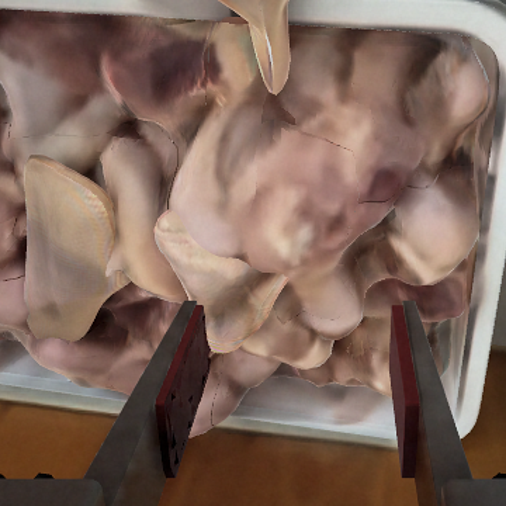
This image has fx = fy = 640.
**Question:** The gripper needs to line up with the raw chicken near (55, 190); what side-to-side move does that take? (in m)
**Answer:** Left 0.120 meters

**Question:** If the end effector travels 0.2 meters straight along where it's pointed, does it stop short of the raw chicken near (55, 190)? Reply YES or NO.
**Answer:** NO

